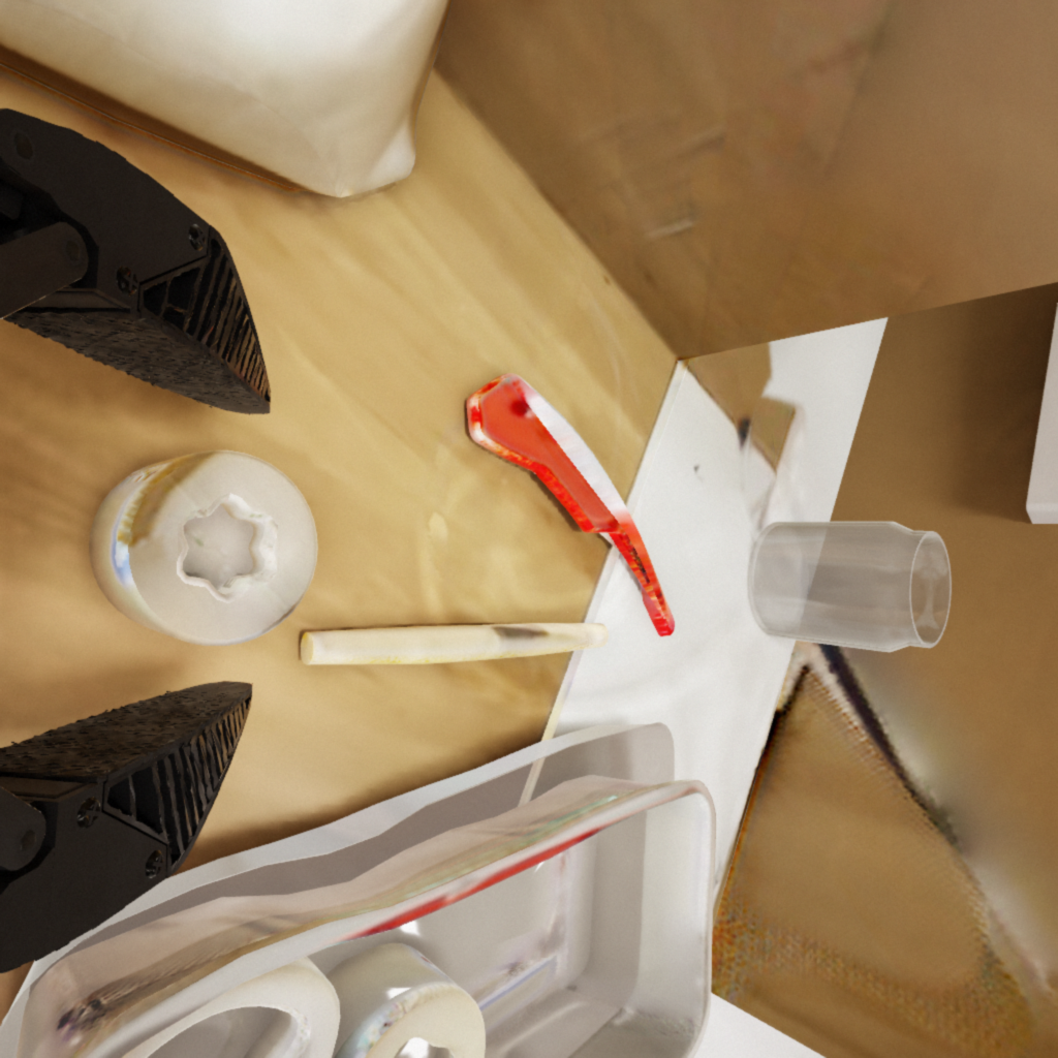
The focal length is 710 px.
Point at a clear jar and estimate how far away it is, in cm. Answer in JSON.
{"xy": [810, 598], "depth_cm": 41.8}
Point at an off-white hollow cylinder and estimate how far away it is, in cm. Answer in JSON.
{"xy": [197, 567], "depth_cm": 20.6}
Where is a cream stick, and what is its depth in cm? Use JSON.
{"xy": [463, 641], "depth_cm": 28.6}
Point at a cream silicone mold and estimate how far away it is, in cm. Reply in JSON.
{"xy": [431, 1004], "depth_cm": 24.0}
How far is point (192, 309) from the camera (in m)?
0.136
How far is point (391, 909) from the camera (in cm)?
20.2
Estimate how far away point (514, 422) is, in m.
0.310
